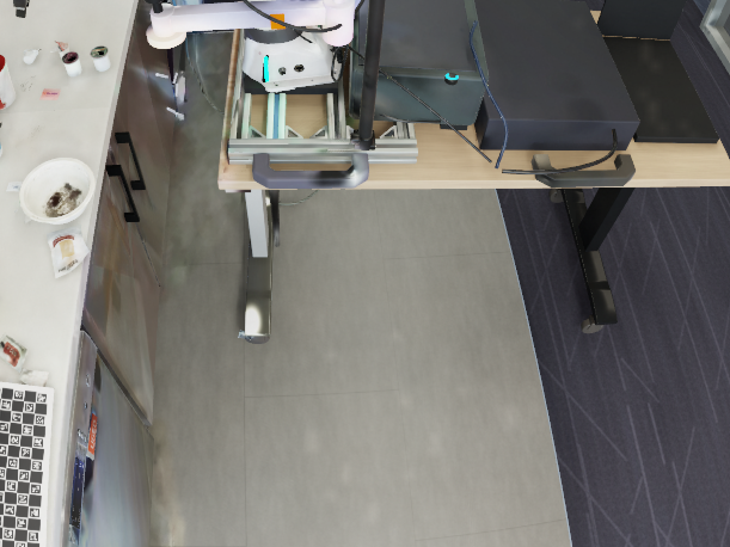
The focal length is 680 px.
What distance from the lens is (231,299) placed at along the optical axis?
2147mm

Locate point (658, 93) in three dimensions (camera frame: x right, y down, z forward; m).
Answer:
(0.737, -0.421, 1.538)

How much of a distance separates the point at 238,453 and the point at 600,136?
1290mm

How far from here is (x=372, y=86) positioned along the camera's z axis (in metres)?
1.207

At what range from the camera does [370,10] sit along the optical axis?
1.065 metres

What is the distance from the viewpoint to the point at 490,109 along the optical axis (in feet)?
4.453

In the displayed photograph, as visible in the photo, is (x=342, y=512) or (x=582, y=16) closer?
(x=582, y=16)

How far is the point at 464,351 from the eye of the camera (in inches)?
83.23

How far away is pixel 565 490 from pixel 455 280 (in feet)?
2.536

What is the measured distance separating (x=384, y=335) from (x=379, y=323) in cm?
4.4

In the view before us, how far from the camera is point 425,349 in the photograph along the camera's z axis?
6.923 feet

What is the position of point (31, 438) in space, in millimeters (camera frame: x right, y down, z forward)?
(-537, 288, 1005)

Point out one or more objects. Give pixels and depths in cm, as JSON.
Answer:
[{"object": "dishwasher door", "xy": [105, 504], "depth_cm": 126.6}]

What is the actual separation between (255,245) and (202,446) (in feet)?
2.022

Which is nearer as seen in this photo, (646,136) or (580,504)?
(646,136)

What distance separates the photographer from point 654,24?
1608 millimetres

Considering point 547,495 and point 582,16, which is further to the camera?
point 547,495

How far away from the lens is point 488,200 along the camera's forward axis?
2419mm
